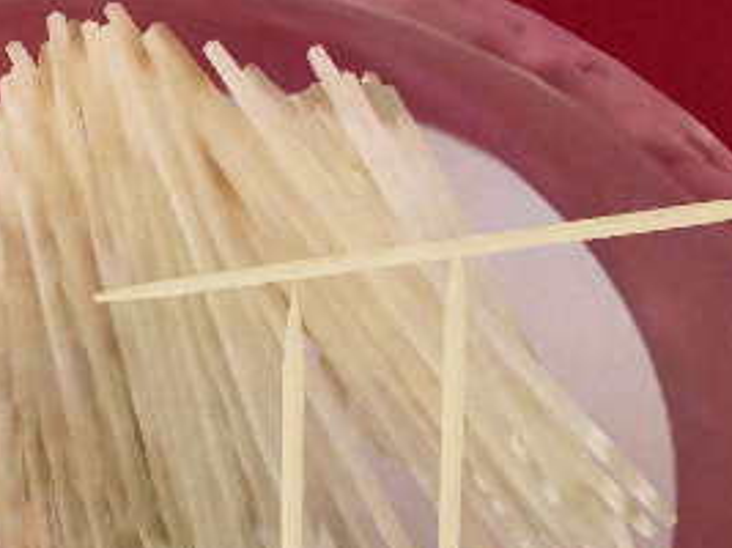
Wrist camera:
<question>How far is the tan wooden skewer near (x=289, y=513) from me, looking through this camera? I need it in millimetres.</question>
<answer>157 millimetres</answer>
<question>what's the real distance pixel (x=149, y=423) to the tan wooden skewer near (x=289, y=513)
I need it in millimetres.</question>
<answer>17 millimetres</answer>
<question>camera to pixel (x=149, y=423) distance pls
I need it in millimetres.</question>
<answer>154 millimetres</answer>
<question>Report the depth value at pixel (x=708, y=297). I need it in millimetres.</question>
<answer>141 millimetres</answer>
<question>What distance is pixel (x=67, y=502) from the camera at? I need it in millimetres.</question>
<answer>157 millimetres</answer>
<question>need distance pixel (x=67, y=502) to pixel (x=467, y=89)
I need it in millimetres.</question>
<answer>58 millimetres</answer>
